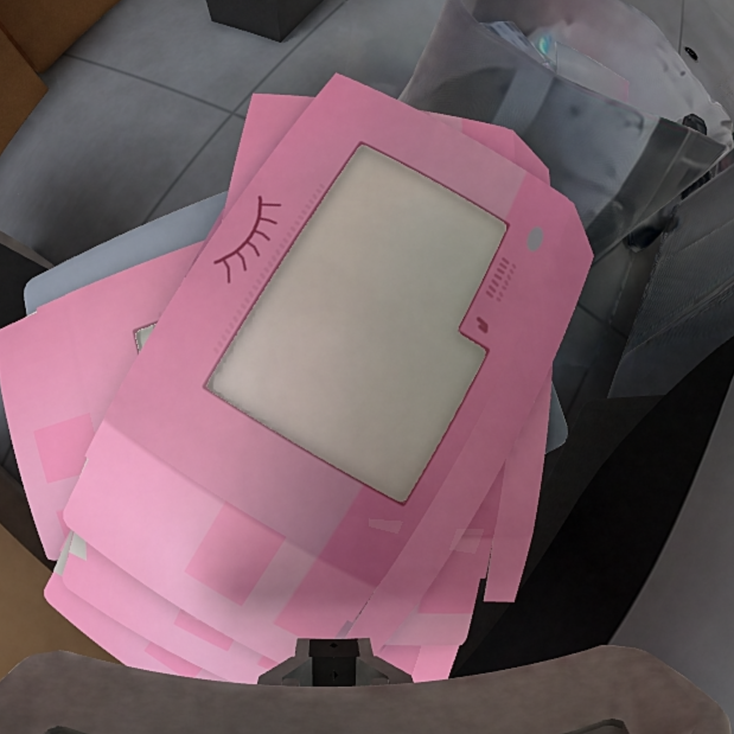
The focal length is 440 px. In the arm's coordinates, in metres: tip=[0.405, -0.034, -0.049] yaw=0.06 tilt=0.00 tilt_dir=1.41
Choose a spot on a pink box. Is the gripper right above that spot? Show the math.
Pink box: pixel (451, 606)
Where the gripper would land: (331, 607)
Offset right in the image: about 0.063 m
Offset up in the image: about -0.007 m
Image right, in the arm's axes = (cos(yaw), sin(yaw)) = (cos(0.06), sin(0.06)) = (0.998, 0.060)
Image up, in the arm's axes = (-sin(yaw), cos(yaw)) = (-0.060, 0.998)
Move = offset right * image right + offset up * image up = 0.063 * (0.998, 0.060) + (-0.007) * (-0.060, 0.998) = (0.063, -0.003) m
New position = tip + move = (0.405, -0.034) + (0.063, -0.003) = (0.468, -0.037) m
Distance to move = sqrt(0.063^2 + (-0.003)^2) = 0.063 m
Lined up (within 0.02 m)? 0.063 >= 0.02, so no
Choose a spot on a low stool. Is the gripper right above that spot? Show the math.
Low stool: pixel (42, 289)
Where the gripper would land: (331, 607)
Offset right in the image: about -0.190 m
Offset up in the image: about 0.173 m
Image right, in the arm's axes = (cos(yaw), sin(yaw)) = (cos(0.06), sin(0.06)) = (0.998, 0.060)
Image up, in the arm's axes = (-sin(yaw), cos(yaw)) = (-0.060, 0.998)
Move = offset right * image right + offset up * image up = -0.190 * (0.998, 0.060) + 0.173 * (-0.060, 0.998) = (-0.200, 0.161) m
New position = tip + move = (0.405, -0.034) + (-0.200, 0.161) = (0.205, 0.127) m
Distance to move = sqrt((-0.200)^2 + 0.161^2) = 0.257 m
Lined up (within 0.02 m)? 0.257 >= 0.02, so no
